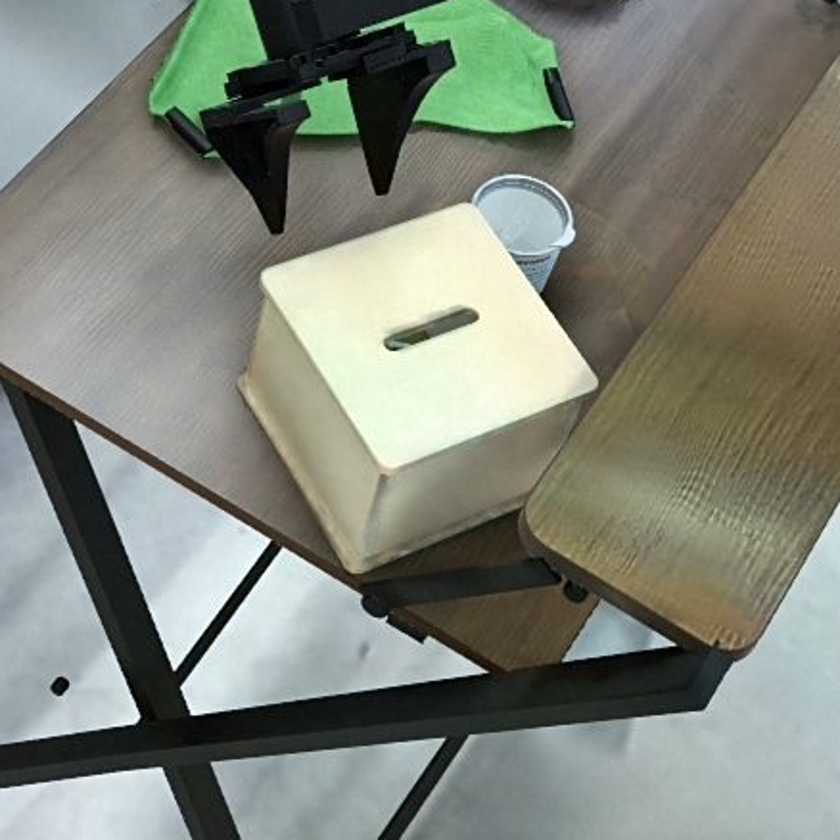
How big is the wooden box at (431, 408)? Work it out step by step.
Actual size ≈ 18.9 cm
Endpoints: (333, 245), (496, 515)
Size in the image = √((496 − 333)² + (515 − 245)²) = 315 px
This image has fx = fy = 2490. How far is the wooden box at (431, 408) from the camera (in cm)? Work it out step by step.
Distance from the camera = focal length × actual size ÷ size in the image = 2490 × 18.9 ÷ 315 = 149.4 cm
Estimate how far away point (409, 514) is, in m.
1.420
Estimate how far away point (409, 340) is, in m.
1.531
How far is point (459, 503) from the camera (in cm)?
144.7
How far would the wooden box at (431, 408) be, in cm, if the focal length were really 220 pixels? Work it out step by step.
Distance from the camera = focal length × actual size ÷ size in the image = 220 × 18.9 ÷ 315 = 13.2 cm
